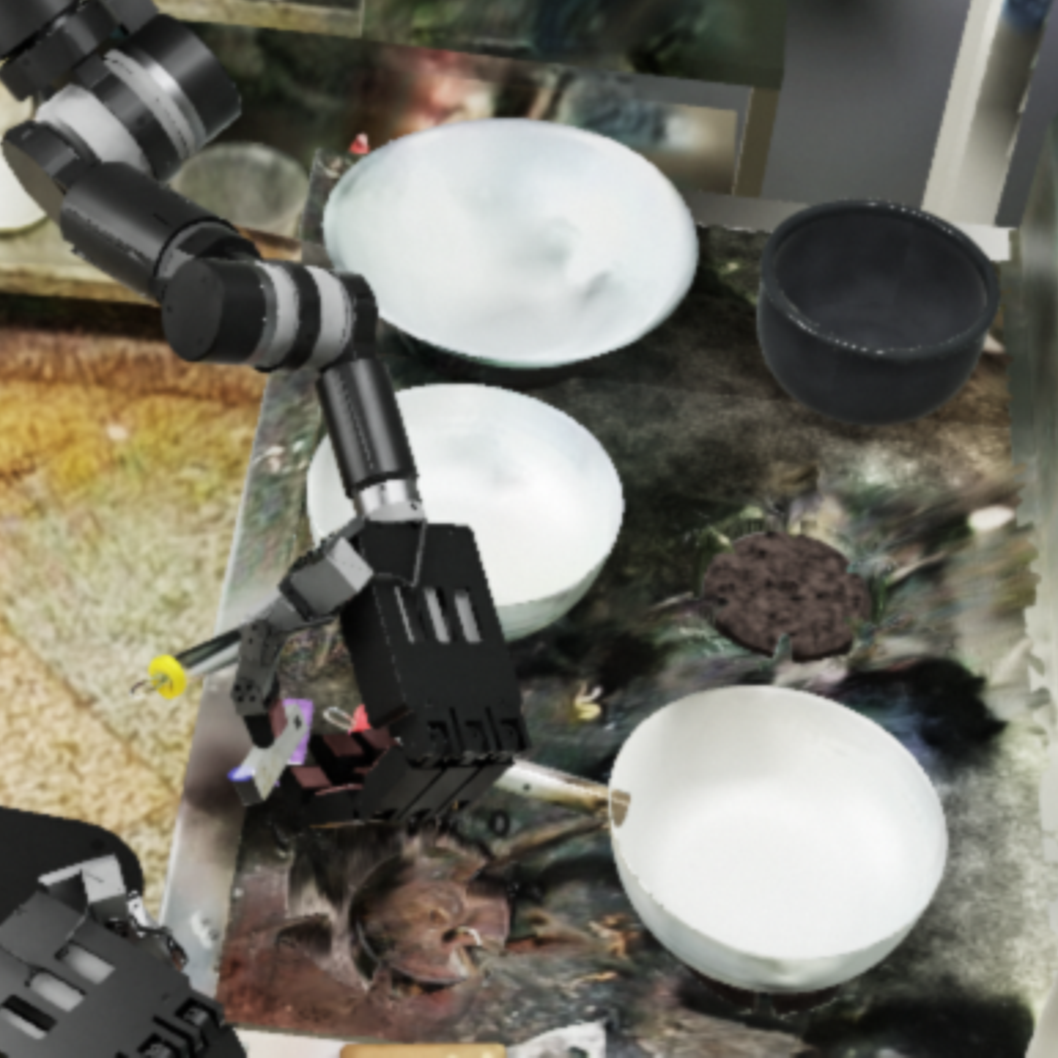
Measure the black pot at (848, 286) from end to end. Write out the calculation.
Real size ≈ 19.9 cm
Edge pixels: (762, 276), (983, 350)
Apparent size = √((983 - 762)² + (350 - 276)²) = 233 px
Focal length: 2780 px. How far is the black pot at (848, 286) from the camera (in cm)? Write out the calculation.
Distance = focal length × real size / apparent size = 2780 × 19.9 / 233 = 237.4 cm
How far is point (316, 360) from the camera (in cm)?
185.5
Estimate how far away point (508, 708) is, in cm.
180.9
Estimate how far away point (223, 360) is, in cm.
181.0
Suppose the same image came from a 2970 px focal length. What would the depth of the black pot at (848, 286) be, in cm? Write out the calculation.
Distance = focal length × real size / apparent size = 2970 × 19.9 / 233 = 253.7 cm
